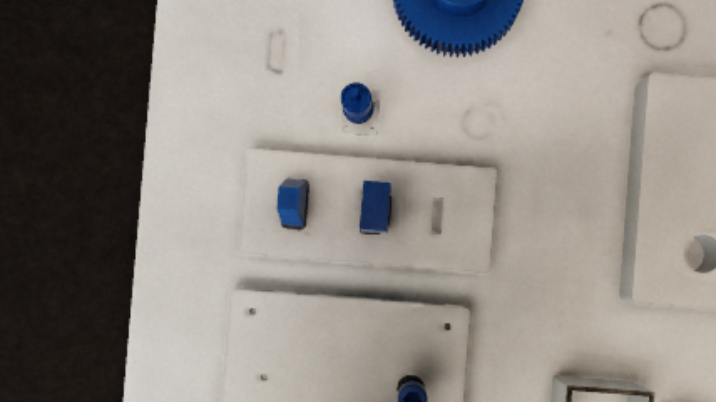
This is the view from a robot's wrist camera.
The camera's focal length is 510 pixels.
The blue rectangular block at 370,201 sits 22.2cm from the camera.
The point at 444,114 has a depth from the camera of 25.0cm.
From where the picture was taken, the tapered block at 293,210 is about 22.4cm away.
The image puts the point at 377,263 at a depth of 23.5cm.
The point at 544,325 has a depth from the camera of 23.3cm.
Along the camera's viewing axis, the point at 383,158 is 24.9cm out.
